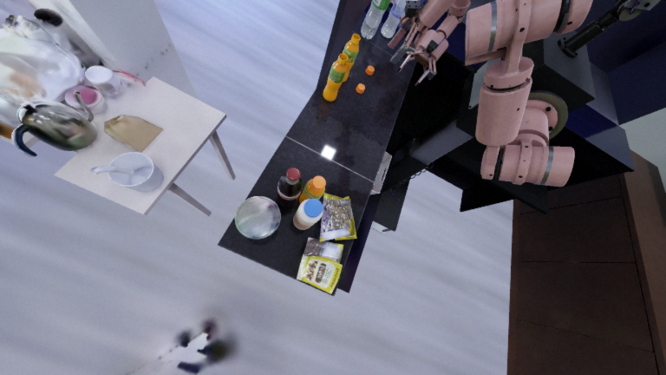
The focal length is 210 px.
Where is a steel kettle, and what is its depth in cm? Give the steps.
Location: (74, 129)
Opposite edges: (47, 100), (57, 149)
Apparent size = √((57 - 47)² + (149 - 100)²) = 50 px
Actual size ≈ 17.9 cm
Depth = focal length · actual size / apparent size = 210 · 17.9 / 50 = 75.2 cm
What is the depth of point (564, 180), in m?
0.421
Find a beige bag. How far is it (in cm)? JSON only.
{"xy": [120, 128], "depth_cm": 83.2}
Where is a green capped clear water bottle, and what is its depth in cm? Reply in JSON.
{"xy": [372, 23], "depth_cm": 83.4}
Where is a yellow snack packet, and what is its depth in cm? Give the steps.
Location: (328, 271)
Opposite edges: (300, 263), (338, 279)
Apparent size = √((338 - 300)² + (279 - 263)²) = 41 px
Actual size ≈ 11.0 cm
Depth = focal length · actual size / apparent size = 210 · 11.0 / 41 = 56.3 cm
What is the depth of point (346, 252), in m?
0.590
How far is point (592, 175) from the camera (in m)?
1.339
